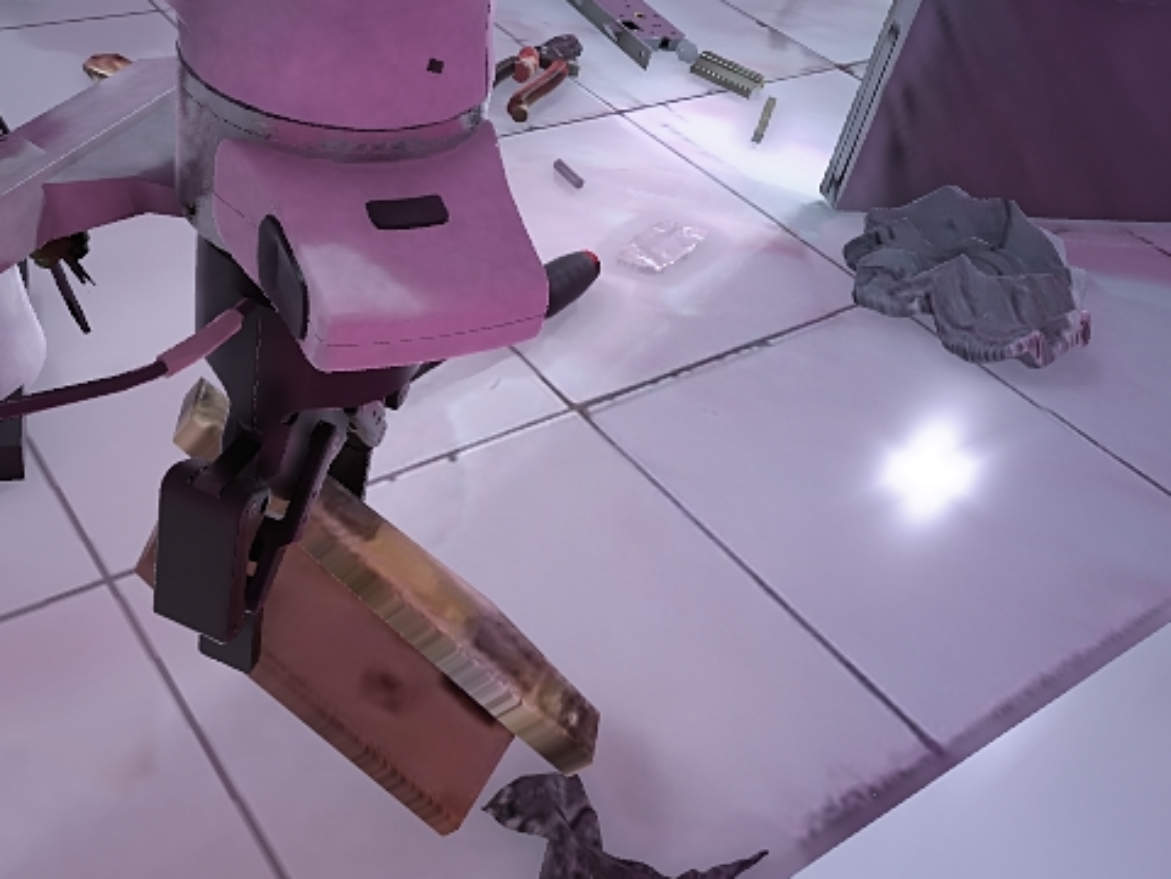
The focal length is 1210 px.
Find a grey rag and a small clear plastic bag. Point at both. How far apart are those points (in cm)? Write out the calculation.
Grey rag: pixel (952, 274), depth: about 83.9 cm
Small clear plastic bag: pixel (657, 252), depth: about 88.4 cm
Offset in the image plane: about 19.7 cm
Depth offset = 88.4 - 83.9 = 4.5 cm
Straight-line distance = sqrt(offset in the image plane^2 + depth offset^2) = sqrt(19.7^2 + 4.5^2) = 20.2 cm
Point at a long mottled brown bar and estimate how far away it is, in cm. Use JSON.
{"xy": [391, 655], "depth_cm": 47.1}
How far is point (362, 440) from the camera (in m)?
0.48
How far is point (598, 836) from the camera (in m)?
0.51
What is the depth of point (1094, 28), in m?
0.89
